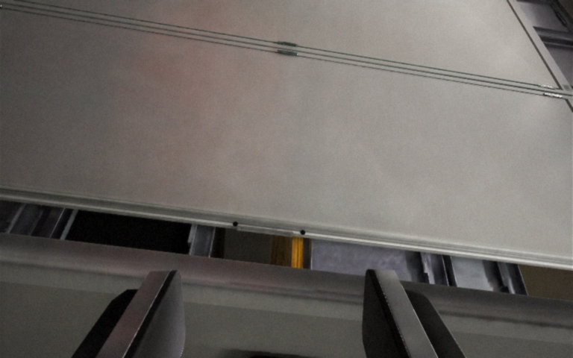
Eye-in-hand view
What distance separates point 541,340 from the cabinet door at 495,163?
[a] 104 cm
[b] 59 cm
a

Compute the depth of the cabinet door at 495,163 in camera coordinates.
[a] 107 cm
[b] 268 cm
[c] 169 cm
[d] 426 cm
a

Please compute the straight-line distance between point 399,148 and point 4,63.
[a] 107 cm
[b] 37 cm
[c] 63 cm
a

Looking at this photo, is point 381,218 farther from the camera than point 544,185?
[a] No
[b] Yes
a

Give the depth of point 4,63 relative to the camera.
[a] 69 cm
[b] 103 cm
[c] 46 cm
[d] 31 cm
b

When you look at this photo, can you tell me which of the two, point 541,340 or point 146,69, is positioned farther away from the camera that took it?
[a] point 541,340
[b] point 146,69
b

the depth at point 569,291?
[a] 58 cm
[b] 260 cm
[c] 123 cm
[d] 549 cm
c

the depth at point 399,148?
[a] 43 cm
[b] 105 cm
[c] 67 cm
b

